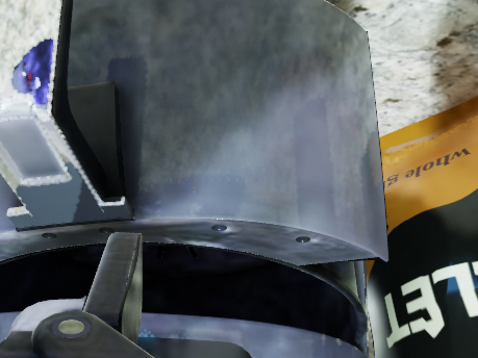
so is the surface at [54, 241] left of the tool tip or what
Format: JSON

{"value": true}

